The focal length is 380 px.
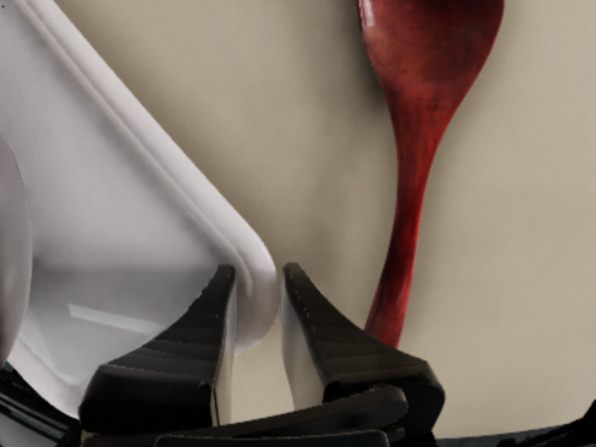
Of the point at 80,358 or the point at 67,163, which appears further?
the point at 80,358

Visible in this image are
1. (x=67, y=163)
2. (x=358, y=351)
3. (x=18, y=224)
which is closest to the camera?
(x=358, y=351)

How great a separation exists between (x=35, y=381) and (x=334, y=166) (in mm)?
215

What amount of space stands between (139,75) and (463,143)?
0.112 metres

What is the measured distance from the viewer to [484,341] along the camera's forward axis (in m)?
0.144

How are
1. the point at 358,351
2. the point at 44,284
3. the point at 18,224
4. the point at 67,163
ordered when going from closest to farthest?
the point at 358,351 < the point at 18,224 < the point at 67,163 < the point at 44,284

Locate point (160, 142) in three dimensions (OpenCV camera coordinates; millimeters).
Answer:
(-39, -23, 101)

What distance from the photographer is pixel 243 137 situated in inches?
4.78

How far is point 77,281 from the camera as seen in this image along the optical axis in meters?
0.145

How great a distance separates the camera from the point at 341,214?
0.128 meters

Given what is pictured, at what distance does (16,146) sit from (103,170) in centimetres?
4.8

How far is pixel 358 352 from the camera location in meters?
0.069

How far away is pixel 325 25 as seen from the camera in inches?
4.04

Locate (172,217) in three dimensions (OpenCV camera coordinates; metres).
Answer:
(-0.042, -0.002, 0.123)

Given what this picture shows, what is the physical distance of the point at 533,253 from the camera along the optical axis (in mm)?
125

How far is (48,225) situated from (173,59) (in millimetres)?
88

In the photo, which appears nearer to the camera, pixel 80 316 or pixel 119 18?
pixel 119 18

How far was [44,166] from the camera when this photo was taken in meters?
0.123

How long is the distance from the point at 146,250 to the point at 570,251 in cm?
16.3

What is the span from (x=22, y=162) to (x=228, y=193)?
0.090 m

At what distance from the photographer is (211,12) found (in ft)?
0.342

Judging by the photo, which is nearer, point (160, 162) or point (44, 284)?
point (160, 162)

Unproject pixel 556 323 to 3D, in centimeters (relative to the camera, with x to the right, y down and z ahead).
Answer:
(11.4, 4.6, 13.7)
